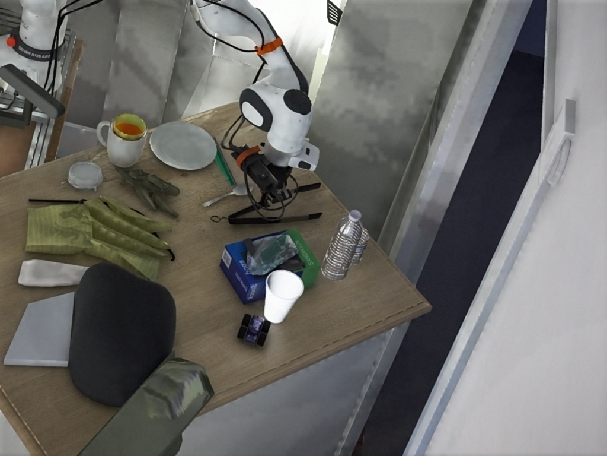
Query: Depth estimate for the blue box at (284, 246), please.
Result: Approximately 3.70 m.
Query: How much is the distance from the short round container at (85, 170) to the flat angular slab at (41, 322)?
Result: Around 0.48 m, point to point.
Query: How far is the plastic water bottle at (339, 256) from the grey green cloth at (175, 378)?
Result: Straight line: 0.61 m.
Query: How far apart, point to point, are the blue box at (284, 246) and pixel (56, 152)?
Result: Just about 0.67 m.
